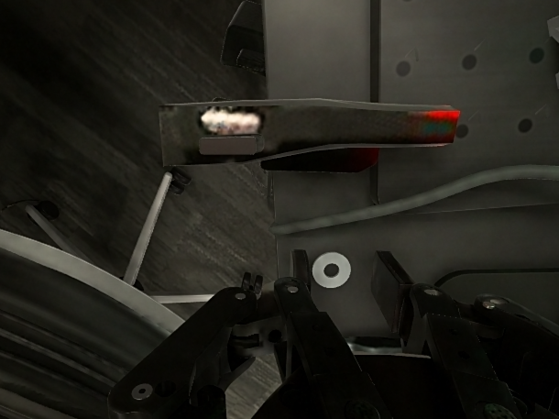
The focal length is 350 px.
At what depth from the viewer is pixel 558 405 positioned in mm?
89

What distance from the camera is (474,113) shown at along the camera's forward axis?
0.488 ft

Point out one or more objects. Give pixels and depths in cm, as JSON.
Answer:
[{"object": "washer", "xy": [336, 257], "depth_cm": 17.4}]

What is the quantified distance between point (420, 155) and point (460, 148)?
0.016m

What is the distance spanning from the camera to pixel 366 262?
0.584 ft

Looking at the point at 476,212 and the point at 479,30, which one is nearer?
the point at 479,30

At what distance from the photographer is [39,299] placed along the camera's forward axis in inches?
16.15

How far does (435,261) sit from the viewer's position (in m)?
0.179

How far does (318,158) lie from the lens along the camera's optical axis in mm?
152

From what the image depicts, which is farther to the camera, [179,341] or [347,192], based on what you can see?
[347,192]

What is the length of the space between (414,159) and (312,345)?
0.327 feet

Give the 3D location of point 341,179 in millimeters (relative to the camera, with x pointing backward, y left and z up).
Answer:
(-168, -28, 13)

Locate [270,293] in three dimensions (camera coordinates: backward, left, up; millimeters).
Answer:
(-132, 4, -33)

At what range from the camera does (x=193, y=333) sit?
99 millimetres

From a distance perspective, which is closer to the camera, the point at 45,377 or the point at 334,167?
the point at 334,167

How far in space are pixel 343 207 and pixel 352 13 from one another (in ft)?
0.267

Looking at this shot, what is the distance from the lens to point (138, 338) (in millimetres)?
444

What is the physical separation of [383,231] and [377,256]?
18 millimetres
